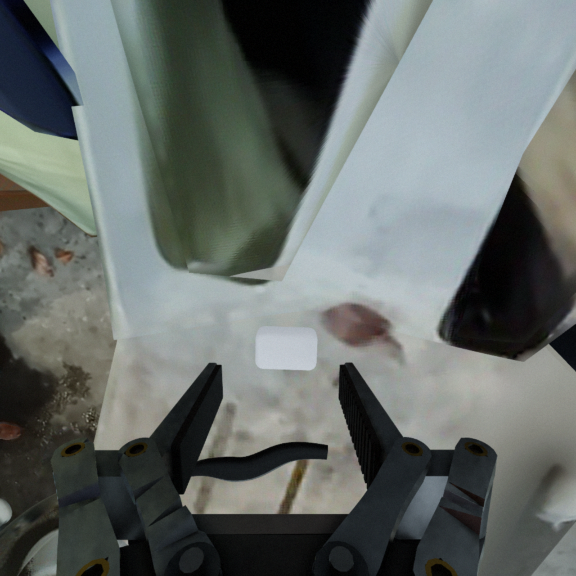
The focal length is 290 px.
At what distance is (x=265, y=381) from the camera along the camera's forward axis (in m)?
0.20

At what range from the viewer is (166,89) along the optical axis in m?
0.15

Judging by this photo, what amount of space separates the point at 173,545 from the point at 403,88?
15.7cm

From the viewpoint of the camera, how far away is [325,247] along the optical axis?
16.4 cm

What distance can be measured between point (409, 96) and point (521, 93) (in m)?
0.04

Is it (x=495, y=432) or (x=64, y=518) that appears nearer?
(x=64, y=518)

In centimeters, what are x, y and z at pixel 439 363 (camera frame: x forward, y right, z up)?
(20.1, 10.5, -5.3)

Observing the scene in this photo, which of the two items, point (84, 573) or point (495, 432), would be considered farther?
point (495, 432)

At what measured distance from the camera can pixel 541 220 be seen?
0.17 metres

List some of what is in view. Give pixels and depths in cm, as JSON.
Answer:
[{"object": "wavy black strip", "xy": [235, 464], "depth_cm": 21.3}]

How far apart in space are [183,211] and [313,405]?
0.16 m

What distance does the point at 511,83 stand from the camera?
0.11 metres

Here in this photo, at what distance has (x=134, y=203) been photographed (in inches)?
6.36

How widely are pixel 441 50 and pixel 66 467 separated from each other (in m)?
0.18

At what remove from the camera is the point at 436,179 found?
0.13 meters

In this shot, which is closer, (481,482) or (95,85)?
(481,482)

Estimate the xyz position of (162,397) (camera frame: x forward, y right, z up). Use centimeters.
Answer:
(20.7, -9.0, -7.9)

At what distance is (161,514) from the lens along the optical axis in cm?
6.7
